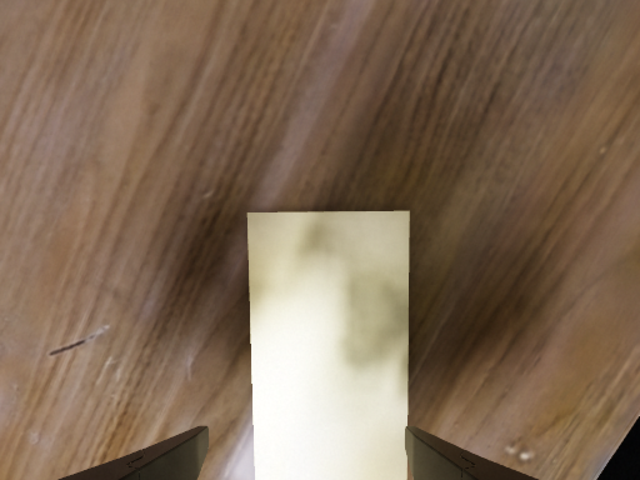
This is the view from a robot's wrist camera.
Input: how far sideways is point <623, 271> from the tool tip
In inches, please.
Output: 6.1 in right
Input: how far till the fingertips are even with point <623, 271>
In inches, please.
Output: 1.0 in
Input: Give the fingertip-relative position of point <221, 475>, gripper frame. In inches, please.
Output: 1.9 in left; 1.9 in down; 1.4 in forward
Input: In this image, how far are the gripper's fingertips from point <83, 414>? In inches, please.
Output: 5.2 in
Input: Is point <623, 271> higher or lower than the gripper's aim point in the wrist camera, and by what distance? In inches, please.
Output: 2.7 in up
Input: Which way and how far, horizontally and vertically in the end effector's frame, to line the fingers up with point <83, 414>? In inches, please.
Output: 4.9 in left; 0.6 in down
